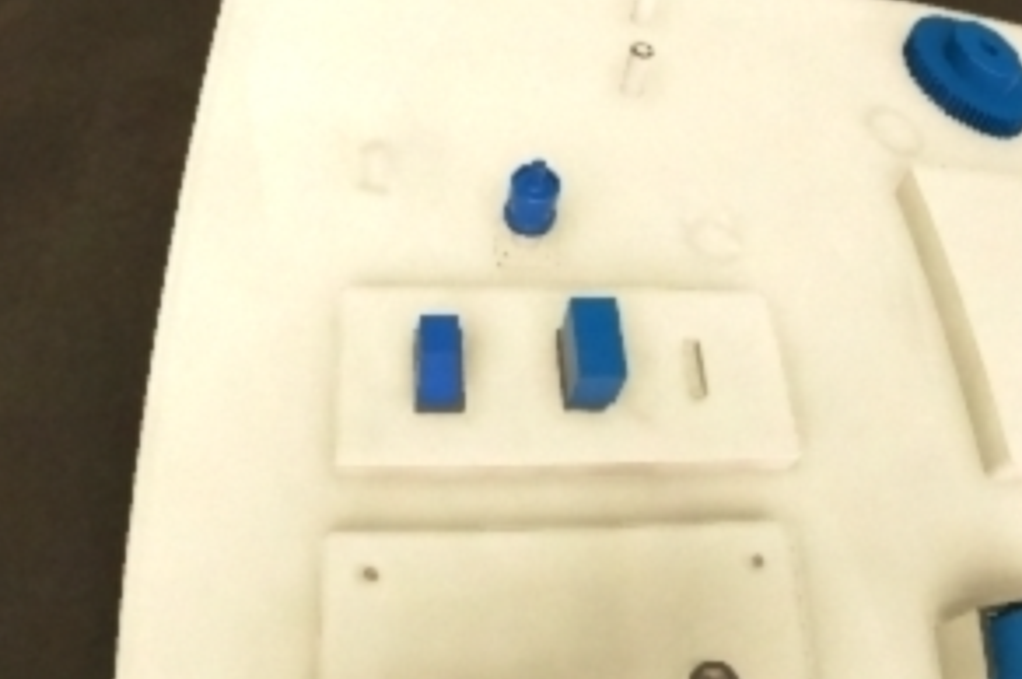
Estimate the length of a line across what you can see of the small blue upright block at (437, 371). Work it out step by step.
True size ≈ 2.1 cm
Edge pixels: (437, 315), (437, 406)
Size in the image = 406 − 315 = 91 px
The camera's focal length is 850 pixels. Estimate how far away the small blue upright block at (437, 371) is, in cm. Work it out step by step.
Depth = focal length × true size ÷ size in the image = 850 × 2.1 ÷ 91 = 19.6 cm
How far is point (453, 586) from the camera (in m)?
0.18
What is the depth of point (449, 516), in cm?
19.9
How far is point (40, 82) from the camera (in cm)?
28.0
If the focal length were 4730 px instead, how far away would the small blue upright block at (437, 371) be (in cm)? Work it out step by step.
Depth = focal length × true size ÷ size in the image = 4730 × 2.1 ÷ 91 = 109.2 cm
